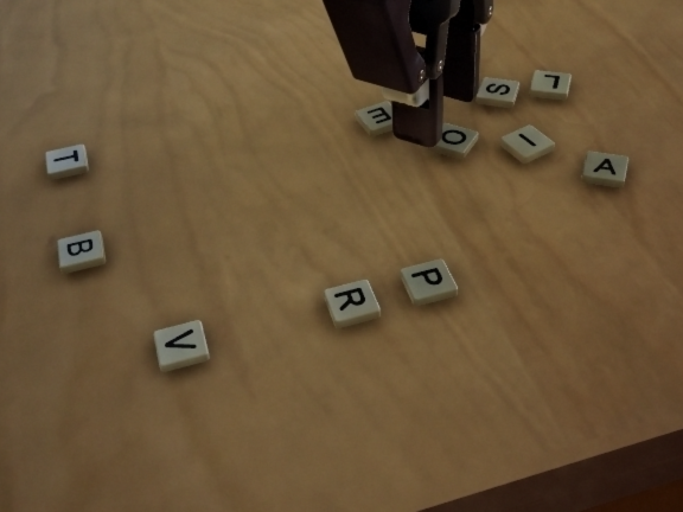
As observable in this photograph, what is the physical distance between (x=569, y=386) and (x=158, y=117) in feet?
0.821

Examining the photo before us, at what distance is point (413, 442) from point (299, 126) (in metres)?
0.192

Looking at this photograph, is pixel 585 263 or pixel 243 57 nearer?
pixel 585 263

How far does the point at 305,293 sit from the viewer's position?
36.9 centimetres

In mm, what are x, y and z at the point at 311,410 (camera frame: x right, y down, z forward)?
(-11, 55, 327)

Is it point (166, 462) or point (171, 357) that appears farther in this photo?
point (171, 357)

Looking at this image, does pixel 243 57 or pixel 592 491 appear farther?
pixel 243 57

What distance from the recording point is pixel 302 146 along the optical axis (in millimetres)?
438

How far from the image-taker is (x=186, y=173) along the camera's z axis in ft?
1.408

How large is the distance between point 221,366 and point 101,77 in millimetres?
219

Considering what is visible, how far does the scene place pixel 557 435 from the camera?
0.312 metres

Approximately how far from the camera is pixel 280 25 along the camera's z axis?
0.519m

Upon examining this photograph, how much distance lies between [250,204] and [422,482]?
0.160 meters

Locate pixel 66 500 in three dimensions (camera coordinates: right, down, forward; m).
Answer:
(-0.092, 0.082, 0.309)

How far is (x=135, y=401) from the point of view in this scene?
13.24 inches

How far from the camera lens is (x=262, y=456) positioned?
0.315m

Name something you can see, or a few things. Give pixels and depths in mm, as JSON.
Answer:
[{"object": "white letter tile", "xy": [190, 347], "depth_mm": 347}]

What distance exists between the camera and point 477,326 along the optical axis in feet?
1.147
